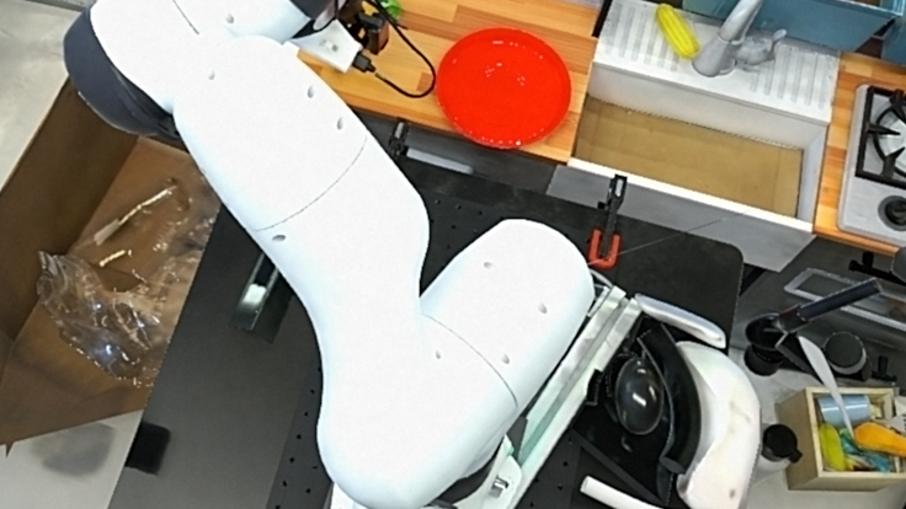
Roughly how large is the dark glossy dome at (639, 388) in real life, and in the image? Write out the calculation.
Real span ≈ 7.7 cm
Endpoints: (639, 358), (639, 434)
Span in pixels = 434 − 358 = 76 px
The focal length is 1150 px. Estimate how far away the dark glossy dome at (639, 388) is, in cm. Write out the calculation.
Distance = focal length × real span / span in pixels = 1150 × 7.7 / 76 = 116.5 cm
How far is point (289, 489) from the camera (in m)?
1.206
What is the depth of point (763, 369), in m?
1.197
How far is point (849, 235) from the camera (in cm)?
148.3
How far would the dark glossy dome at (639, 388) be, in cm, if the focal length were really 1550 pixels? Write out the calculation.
Distance = focal length × real span / span in pixels = 1550 × 7.7 / 76 = 157.0 cm
